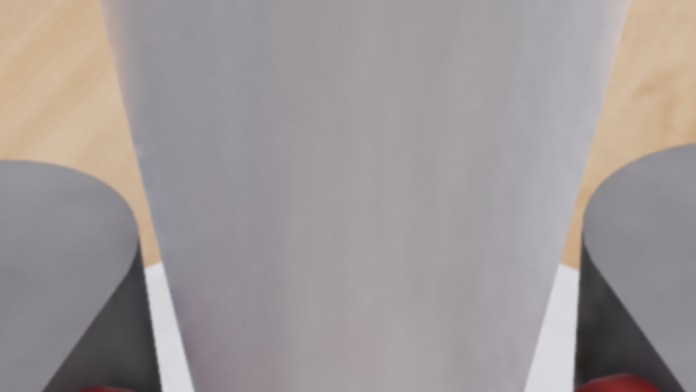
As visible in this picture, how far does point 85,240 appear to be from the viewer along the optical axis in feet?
0.247

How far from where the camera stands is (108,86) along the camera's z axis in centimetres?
31.3

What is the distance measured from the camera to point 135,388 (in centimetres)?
7.6

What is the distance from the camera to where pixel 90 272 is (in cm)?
7.3

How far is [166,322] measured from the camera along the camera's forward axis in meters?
0.274

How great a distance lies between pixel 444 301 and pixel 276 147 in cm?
1.2

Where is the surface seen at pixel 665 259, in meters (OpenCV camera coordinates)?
(0.016, 0.003, 0.072)

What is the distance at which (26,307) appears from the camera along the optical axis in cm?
7.1

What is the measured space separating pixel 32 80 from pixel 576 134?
10.98 inches

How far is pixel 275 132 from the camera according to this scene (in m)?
0.042

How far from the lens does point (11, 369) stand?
0.219 feet

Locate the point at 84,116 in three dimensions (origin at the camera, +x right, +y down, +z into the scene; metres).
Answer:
(-0.059, -0.018, 0.310)

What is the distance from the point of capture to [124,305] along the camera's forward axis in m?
0.073

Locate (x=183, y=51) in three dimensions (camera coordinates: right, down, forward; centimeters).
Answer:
(-0.5, -0.4, 4.1)

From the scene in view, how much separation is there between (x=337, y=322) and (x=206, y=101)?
1.4 cm
